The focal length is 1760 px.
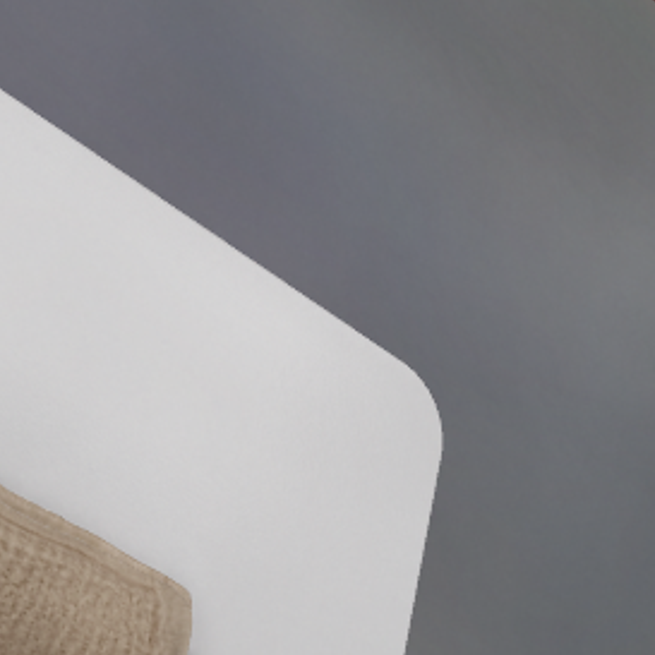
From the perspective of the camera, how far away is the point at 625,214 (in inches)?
103.11

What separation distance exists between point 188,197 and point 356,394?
1117 mm

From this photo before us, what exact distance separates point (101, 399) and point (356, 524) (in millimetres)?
164

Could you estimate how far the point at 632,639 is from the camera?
231.3cm

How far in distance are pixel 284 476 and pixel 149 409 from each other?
86 millimetres

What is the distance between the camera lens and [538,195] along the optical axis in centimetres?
249.0

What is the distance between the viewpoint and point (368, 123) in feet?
7.509

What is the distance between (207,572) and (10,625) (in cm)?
12.4

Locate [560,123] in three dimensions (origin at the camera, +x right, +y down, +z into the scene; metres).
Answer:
(0.333, -0.292, 2.582)

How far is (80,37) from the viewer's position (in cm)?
199.4

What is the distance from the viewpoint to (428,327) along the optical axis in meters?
2.239

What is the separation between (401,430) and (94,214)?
0.702 ft

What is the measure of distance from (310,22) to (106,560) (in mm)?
1573

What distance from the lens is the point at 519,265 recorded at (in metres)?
2.408

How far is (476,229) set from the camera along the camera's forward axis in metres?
2.370

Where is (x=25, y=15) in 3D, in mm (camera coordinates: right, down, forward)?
(-334, -344, 1947)

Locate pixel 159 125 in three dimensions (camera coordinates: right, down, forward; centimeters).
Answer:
(-19.4, -23.2, 203.3)

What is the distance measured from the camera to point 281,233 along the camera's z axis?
2.113m
